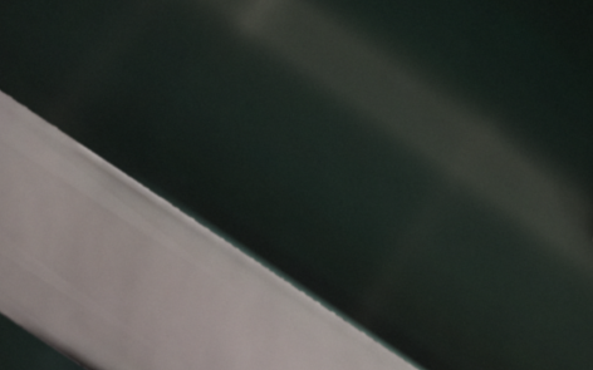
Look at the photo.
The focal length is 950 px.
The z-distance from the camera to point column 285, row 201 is 23 cm.
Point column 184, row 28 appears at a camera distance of 23 cm.
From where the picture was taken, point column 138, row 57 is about 23 cm away.
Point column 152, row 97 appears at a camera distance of 23 cm.
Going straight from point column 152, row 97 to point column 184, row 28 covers 2 cm.
